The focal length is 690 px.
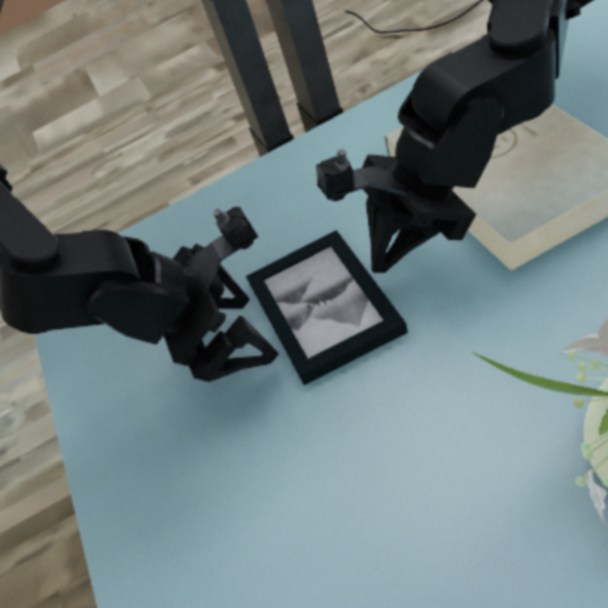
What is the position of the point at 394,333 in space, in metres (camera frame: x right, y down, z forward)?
(0.083, 0.027, 0.654)

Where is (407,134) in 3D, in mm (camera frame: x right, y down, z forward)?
(88, -145, 594)

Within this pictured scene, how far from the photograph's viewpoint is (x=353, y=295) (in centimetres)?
69.2

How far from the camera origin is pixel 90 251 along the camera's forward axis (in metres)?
0.545

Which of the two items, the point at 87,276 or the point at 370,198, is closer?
the point at 87,276

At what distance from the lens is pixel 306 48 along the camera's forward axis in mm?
1040

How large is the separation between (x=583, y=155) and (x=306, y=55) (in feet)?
1.653

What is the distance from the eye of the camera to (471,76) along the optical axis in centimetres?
56.1

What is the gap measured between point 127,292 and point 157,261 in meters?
0.047

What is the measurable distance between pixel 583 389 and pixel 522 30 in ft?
0.937

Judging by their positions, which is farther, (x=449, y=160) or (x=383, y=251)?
(x=383, y=251)

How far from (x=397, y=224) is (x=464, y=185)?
0.066 metres

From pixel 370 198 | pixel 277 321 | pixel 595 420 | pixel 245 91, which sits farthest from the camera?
pixel 245 91

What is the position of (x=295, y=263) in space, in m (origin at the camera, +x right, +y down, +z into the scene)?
(-0.009, -0.044, 0.737)

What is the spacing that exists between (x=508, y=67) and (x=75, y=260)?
0.377 m

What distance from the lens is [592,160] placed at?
0.686 metres

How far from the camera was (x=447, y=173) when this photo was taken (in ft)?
1.931

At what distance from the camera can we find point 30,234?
527 mm

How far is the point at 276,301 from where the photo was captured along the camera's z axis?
0.712 m

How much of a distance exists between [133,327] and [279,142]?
639 millimetres

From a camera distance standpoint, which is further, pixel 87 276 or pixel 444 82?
pixel 444 82

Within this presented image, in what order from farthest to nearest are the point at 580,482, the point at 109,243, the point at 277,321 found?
the point at 277,321
the point at 109,243
the point at 580,482

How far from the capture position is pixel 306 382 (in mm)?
651
